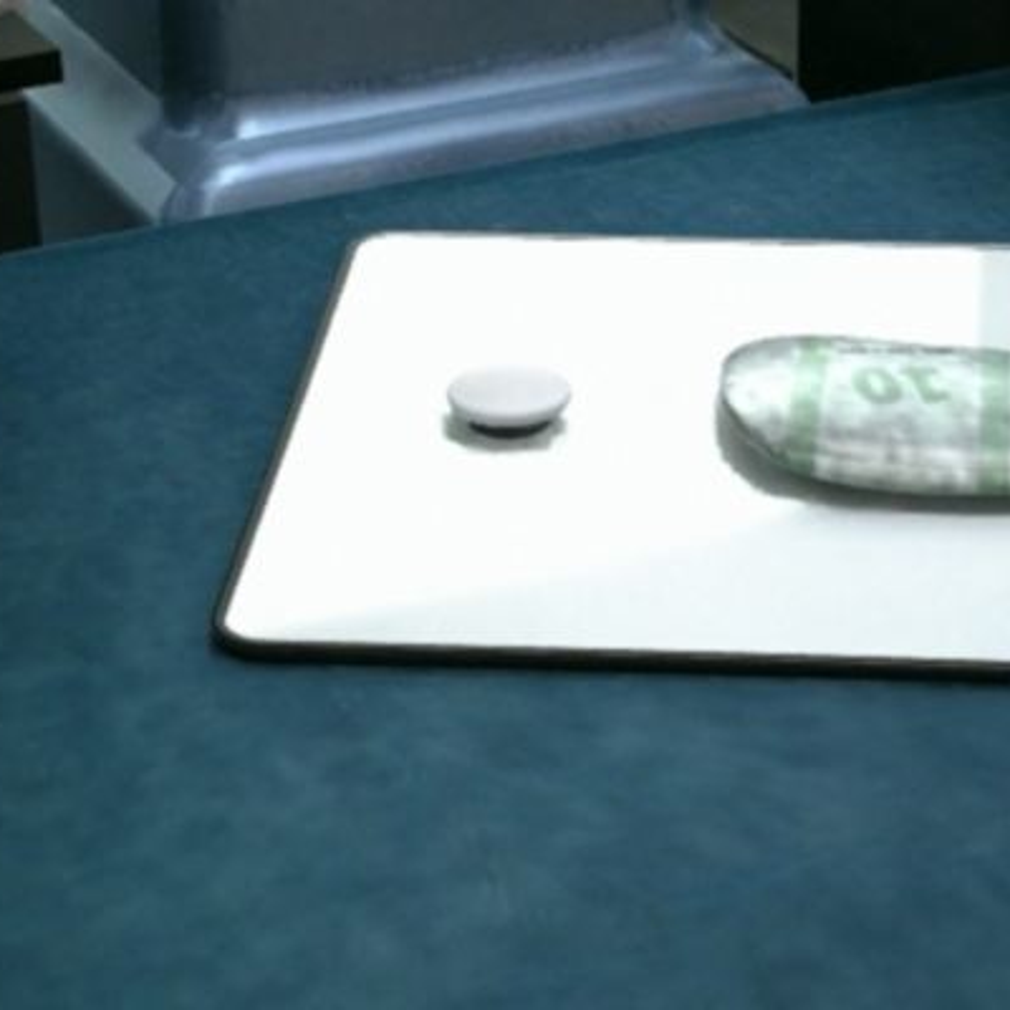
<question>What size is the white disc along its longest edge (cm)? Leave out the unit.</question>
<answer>2.9</answer>
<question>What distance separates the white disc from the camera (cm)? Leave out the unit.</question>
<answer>73.8</answer>
